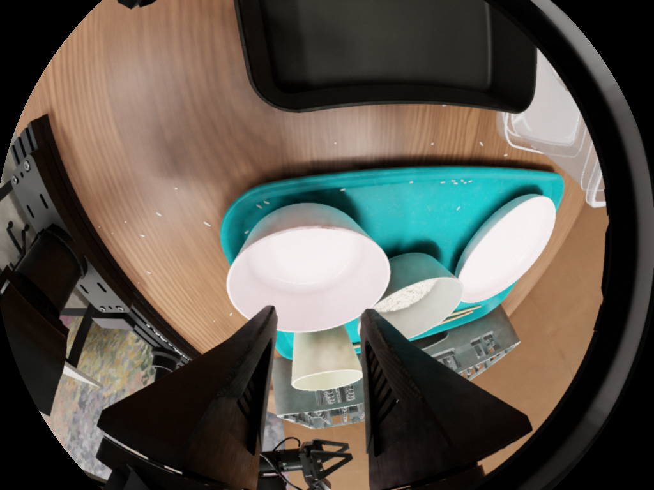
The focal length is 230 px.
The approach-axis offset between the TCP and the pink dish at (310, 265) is 4 inches.
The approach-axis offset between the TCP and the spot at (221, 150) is 3 inches.
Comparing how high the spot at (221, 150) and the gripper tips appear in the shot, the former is higher.
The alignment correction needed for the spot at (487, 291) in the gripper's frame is 10 inches right and 5 inches down.
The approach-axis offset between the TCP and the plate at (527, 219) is 5 inches.
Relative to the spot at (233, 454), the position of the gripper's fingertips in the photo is higher.
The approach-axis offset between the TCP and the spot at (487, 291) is 6 inches.
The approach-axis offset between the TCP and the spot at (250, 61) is 1 inch.
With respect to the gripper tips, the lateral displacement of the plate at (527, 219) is 11 inches right.
